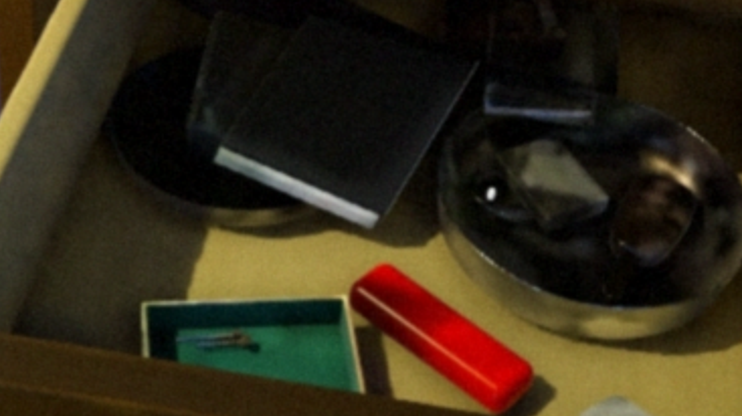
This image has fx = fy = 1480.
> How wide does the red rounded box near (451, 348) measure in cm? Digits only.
2.2
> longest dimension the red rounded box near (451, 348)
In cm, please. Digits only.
7.3
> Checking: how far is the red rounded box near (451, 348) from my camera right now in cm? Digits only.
52.5
